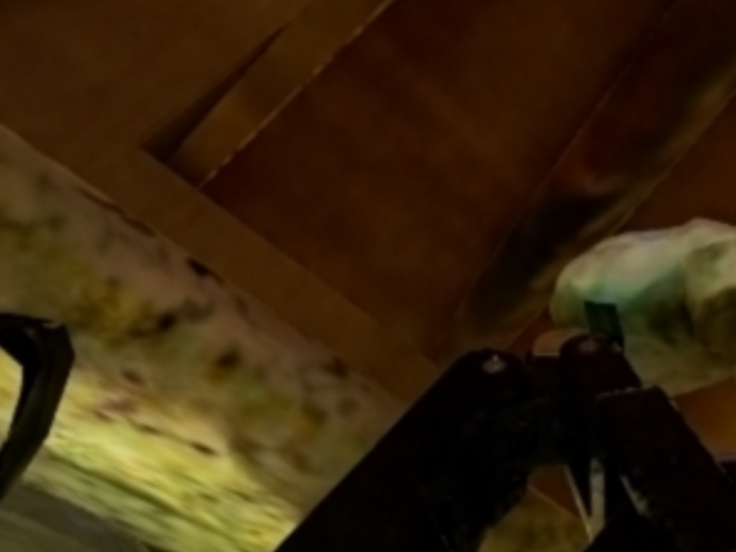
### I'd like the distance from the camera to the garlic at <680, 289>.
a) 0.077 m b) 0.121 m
b

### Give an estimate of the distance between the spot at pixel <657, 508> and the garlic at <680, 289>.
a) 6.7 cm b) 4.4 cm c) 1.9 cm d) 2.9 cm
a

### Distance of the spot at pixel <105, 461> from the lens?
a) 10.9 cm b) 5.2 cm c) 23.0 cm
c

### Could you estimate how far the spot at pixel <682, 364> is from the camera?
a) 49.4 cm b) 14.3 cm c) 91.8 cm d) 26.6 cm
b

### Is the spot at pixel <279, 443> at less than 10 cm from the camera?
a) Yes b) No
b

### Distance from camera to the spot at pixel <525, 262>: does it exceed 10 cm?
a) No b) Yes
b

